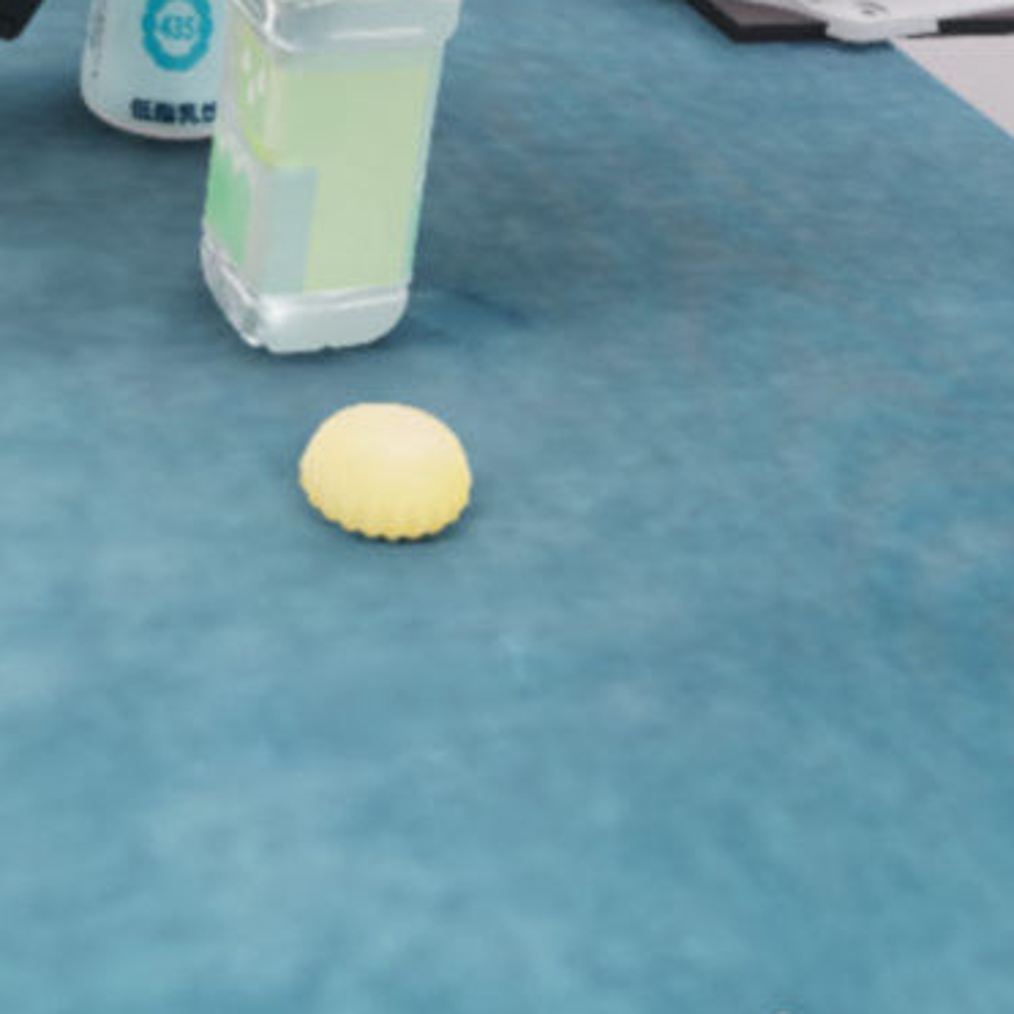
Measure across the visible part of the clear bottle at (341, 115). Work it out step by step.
Actual size ≈ 6.7 cm
Edges: (215, 106), (433, 122)
Size in the image = sqrt((433 - 215)^2 + (122 - 106)^2) = 219 px
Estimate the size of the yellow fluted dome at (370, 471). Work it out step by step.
Actual size ≈ 4.5 cm
Edges: (302, 471), (468, 471)
Size in the image = 468 - 302 = 166 px
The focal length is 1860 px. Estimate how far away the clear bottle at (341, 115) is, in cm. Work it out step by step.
Depth = focal length * actual size / size in the image = 1860 * 6.7 / 219 = 56.9 cm
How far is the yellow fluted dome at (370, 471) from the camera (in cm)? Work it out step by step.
Depth = focal length * actual size / size in the image = 1860 * 4.5 / 166 = 50.4 cm
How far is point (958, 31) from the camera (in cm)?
86.1
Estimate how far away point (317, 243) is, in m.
0.547
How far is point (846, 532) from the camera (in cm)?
52.4
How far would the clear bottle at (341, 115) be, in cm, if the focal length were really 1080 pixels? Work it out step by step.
Depth = focal length * actual size / size in the image = 1080 * 6.7 / 219 = 33.0 cm
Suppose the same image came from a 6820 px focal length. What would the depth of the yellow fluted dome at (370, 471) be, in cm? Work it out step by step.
Depth = focal length * actual size / size in the image = 6820 * 4.5 / 166 = 184.9 cm
